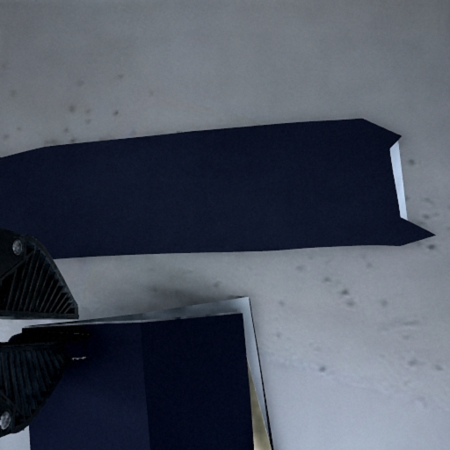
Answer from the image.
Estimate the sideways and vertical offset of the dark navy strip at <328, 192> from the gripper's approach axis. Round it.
You'd move 11 cm right and 7 cm up.

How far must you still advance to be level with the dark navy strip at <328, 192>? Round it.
Around 4 cm forward.

